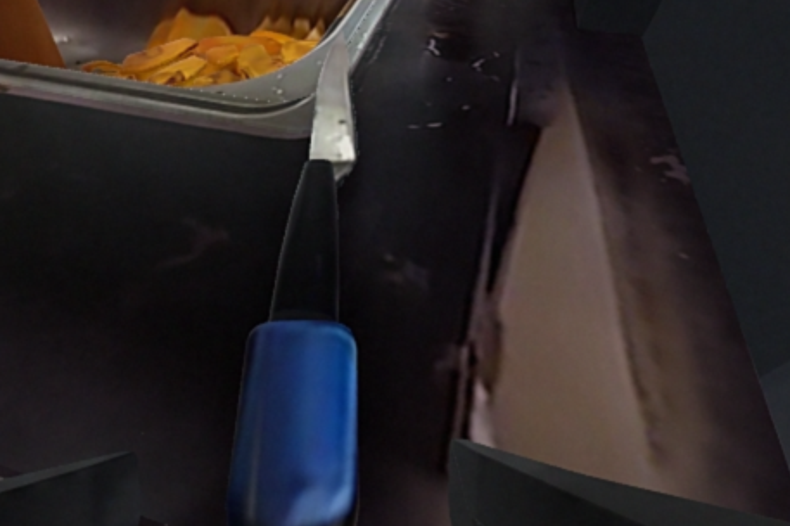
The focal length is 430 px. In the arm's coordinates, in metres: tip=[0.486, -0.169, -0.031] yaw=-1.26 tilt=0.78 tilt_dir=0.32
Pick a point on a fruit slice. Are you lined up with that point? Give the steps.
Fruit slice: at (152, 61)
Where the gripper would land if lowered straight down: (299, 497)
Offset right in the picture ≈ -0.133 m
Offset up in the picture ≈ 0.294 m
Picture right, in the arm's axes = (cos(yaw), sin(yaw)) = (cos(-1.26), sin(-1.26)) = (0.306, -0.952)
Picture up, in the arm's axes = (-sin(yaw), cos(yaw)) = (0.952, 0.306)
Move = offset right × picture right + offset up × picture up = -0.133 × (0.306, -0.952) + 0.294 × (0.952, 0.306) = (0.239, 0.217) m
Goal = tip + move = (0.486, -0.169) + (0.239, 0.217) = (0.725, 0.048) m
Distance to move = √(0.239² + 0.217²) = 0.323 m
Lined up (within 0.02 m)? 0.323 ≥ 0.02, so no
